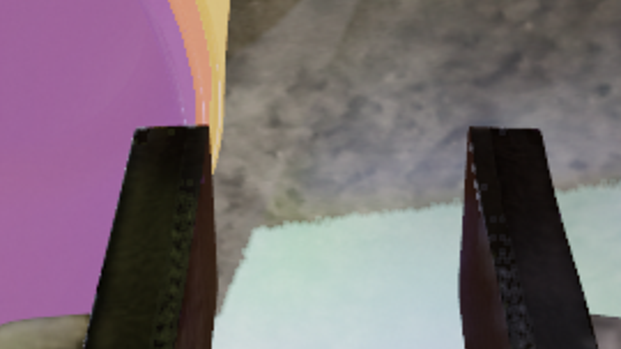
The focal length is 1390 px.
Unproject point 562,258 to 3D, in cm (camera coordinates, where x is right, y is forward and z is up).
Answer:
(2.1, 11.6, -0.7)

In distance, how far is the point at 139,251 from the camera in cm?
11.7

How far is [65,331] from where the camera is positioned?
11.3 cm

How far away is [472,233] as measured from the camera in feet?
0.42

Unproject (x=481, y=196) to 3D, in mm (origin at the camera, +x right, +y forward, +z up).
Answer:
(15, 123, -2)

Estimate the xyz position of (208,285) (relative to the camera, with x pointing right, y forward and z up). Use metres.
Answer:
(-0.010, 0.132, -0.011)

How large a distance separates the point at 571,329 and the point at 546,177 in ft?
0.07

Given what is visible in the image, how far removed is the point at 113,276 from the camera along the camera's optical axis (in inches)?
4.51

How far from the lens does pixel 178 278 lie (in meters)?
0.11

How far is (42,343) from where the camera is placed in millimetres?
112

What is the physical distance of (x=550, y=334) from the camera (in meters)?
0.11

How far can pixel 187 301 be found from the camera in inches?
4.52

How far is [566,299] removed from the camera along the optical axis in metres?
0.11
